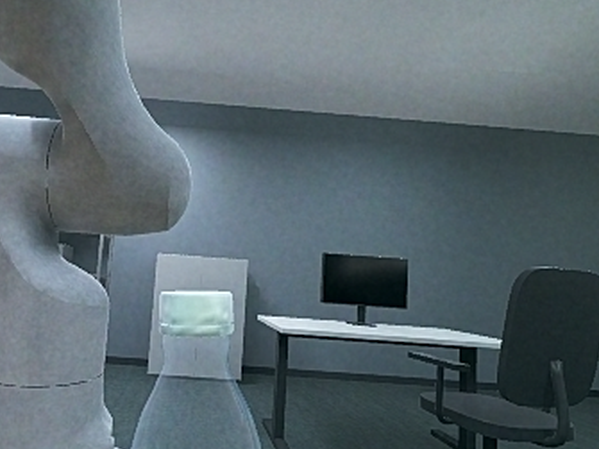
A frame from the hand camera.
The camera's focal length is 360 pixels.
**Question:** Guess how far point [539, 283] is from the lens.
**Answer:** 171.7 centimeters.

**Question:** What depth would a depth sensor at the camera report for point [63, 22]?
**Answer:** 23.3 centimeters.

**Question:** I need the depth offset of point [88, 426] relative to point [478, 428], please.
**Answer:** -143.7 centimeters.

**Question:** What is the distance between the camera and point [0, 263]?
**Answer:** 24.6 centimeters.

